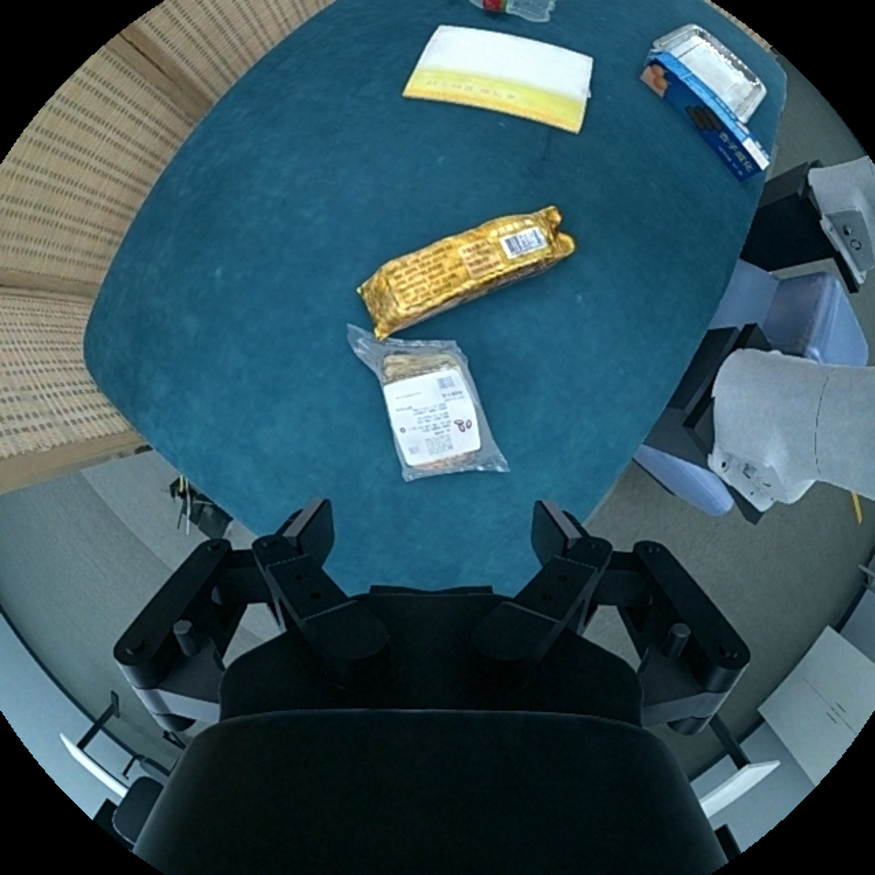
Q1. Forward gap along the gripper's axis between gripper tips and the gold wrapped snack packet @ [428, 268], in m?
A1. 0.146 metres.

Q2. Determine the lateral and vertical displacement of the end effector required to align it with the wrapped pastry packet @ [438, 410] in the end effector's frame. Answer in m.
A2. Right: 0.004 metres and up: 0.027 metres.

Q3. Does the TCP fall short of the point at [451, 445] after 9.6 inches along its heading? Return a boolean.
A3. False

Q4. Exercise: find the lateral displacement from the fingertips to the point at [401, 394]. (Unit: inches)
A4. Left: 1.0 inches.

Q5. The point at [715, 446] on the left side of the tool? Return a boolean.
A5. False

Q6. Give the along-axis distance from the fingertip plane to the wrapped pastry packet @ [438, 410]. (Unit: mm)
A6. 135 millimetres.

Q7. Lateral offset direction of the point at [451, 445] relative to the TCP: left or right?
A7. Right.

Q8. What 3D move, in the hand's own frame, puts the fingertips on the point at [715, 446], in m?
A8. Right: 0.315 metres, down: 0.010 metres and forward: 0.161 metres.

